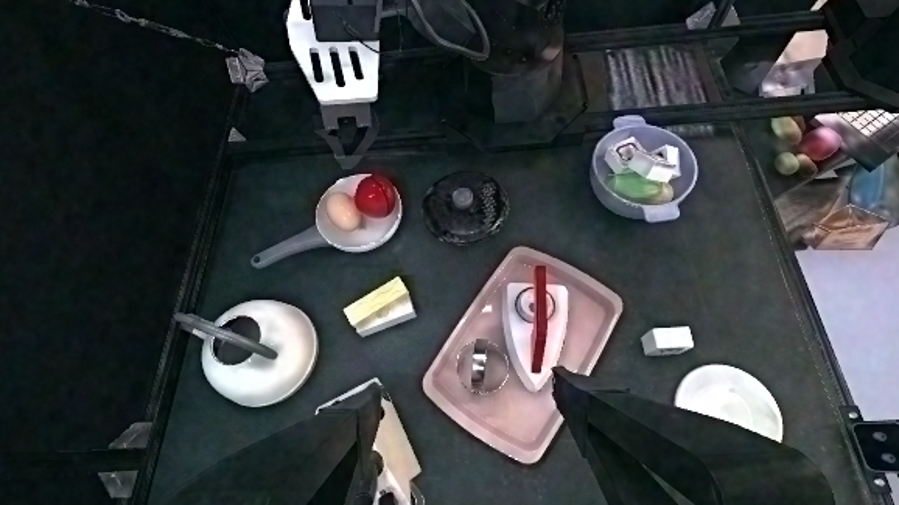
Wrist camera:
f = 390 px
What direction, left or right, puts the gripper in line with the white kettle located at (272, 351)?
Left.

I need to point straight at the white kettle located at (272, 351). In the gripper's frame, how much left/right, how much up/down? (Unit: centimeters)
Left: 18.0 centimeters, down: 11.7 centimeters.

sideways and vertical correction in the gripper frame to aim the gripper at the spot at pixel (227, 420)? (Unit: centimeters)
Left: 25.9 centimeters, down: 22.0 centimeters.

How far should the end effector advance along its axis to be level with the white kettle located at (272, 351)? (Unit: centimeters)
21.8 centimeters.

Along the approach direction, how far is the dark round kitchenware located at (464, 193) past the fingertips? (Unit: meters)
0.385 meters.

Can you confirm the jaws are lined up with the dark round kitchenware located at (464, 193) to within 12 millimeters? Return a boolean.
False

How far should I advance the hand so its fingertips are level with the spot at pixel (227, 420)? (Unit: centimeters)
24.2 centimeters.

